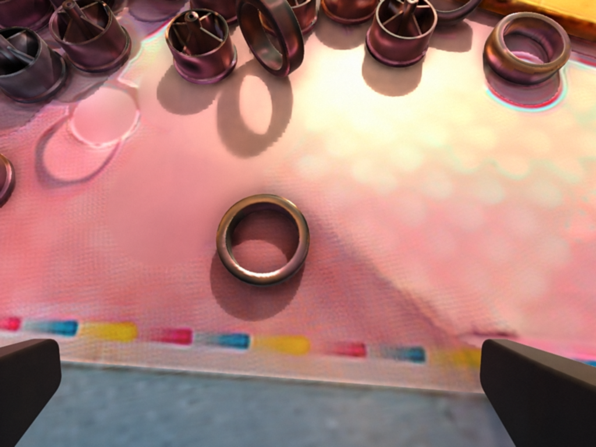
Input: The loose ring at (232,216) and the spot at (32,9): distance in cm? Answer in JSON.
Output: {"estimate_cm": 14}
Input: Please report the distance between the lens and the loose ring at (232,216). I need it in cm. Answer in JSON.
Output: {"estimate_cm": 11}
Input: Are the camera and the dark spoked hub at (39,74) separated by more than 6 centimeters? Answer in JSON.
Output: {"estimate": true}
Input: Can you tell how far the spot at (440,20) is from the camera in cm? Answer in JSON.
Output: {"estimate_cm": 14}
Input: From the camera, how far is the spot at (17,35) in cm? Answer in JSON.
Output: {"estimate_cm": 12}
